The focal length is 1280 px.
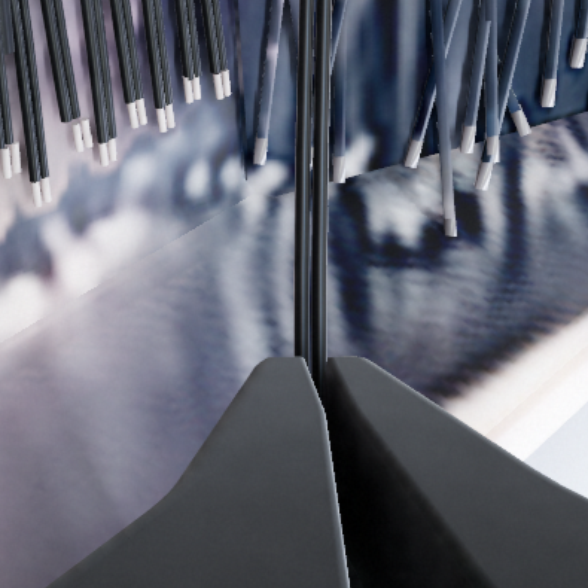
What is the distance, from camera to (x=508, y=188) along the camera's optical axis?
0.194 meters

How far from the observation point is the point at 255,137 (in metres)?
0.176

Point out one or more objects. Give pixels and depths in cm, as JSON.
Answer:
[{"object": "black wire", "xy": [319, 165], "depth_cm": 9.7}]

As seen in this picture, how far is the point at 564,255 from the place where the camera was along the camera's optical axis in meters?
0.185

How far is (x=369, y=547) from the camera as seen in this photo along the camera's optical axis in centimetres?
6.9

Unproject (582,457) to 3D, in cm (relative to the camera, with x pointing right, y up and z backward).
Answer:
(6.6, -3.8, -29.9)

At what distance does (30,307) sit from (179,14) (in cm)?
4.0

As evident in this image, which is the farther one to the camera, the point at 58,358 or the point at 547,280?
the point at 547,280

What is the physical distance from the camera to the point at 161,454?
0.147 meters

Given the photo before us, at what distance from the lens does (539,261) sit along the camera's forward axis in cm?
18.3

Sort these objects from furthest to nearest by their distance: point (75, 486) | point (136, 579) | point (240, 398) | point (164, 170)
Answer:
1. point (164, 170)
2. point (75, 486)
3. point (240, 398)
4. point (136, 579)

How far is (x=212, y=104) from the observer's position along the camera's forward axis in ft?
0.562

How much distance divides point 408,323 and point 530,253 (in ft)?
0.083

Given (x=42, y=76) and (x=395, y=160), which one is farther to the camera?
(x=395, y=160)

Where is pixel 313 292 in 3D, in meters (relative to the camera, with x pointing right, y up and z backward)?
(0.001, 0.000, -0.096)

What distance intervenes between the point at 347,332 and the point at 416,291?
1.3cm

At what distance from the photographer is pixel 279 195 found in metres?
0.183
